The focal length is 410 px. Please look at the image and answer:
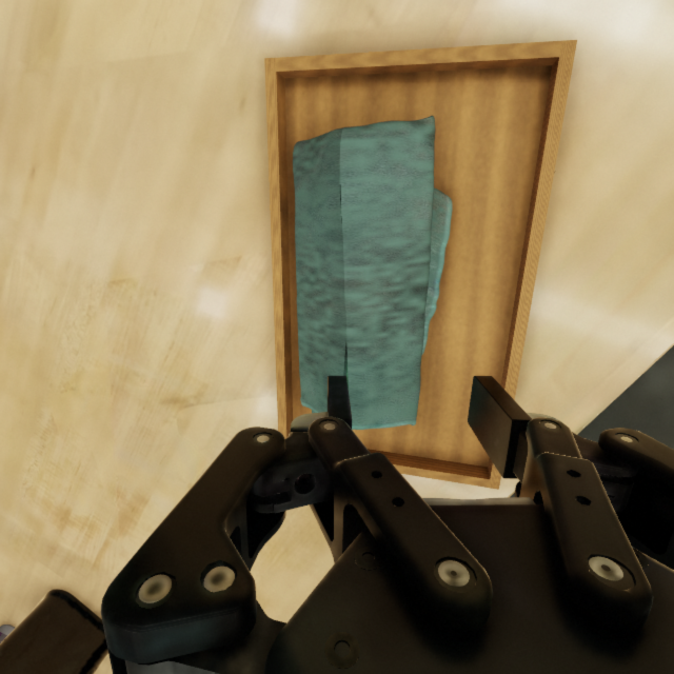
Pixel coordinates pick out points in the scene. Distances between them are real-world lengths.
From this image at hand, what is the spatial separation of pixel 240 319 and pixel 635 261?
1.006 feet

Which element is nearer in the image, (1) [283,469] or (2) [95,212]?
(1) [283,469]

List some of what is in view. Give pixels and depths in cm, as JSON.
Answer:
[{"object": "teal towel", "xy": [358, 192], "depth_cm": 24.9}, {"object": "wooden tray wall", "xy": [348, 61], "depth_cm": 26.4}]

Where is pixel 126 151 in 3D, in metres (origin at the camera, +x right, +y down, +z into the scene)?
(-0.176, -0.155, 0.345)

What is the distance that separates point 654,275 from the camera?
284 millimetres

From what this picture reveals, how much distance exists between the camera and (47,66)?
33.8 cm

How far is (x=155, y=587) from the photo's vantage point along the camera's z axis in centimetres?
6.8

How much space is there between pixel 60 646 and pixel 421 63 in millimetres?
741

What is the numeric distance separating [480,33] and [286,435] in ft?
1.085

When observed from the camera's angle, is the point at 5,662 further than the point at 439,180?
Yes

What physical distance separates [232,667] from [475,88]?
31.2cm

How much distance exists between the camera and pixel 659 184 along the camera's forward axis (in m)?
0.267

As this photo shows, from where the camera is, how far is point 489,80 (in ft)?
0.867

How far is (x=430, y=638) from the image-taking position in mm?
62

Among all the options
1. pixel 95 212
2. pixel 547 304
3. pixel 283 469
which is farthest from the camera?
pixel 95 212

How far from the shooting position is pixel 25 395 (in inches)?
18.33

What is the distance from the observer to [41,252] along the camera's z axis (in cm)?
39.8

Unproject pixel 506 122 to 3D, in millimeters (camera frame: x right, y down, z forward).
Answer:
(110, -140, 269)
